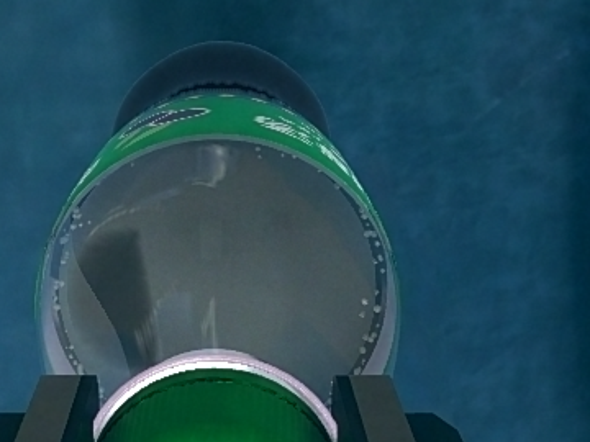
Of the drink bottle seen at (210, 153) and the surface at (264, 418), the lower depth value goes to the surface at (264, 418).
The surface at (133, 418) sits 14 centimeters from the camera.
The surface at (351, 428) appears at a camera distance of 14 centimeters.
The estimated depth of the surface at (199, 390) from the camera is 14 centimeters.
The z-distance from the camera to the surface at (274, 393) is 14 centimeters.
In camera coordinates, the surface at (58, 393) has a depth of 14 centimeters.
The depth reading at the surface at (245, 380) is 14 centimeters.
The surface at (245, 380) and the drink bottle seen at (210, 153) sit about 6 centimeters from each other.
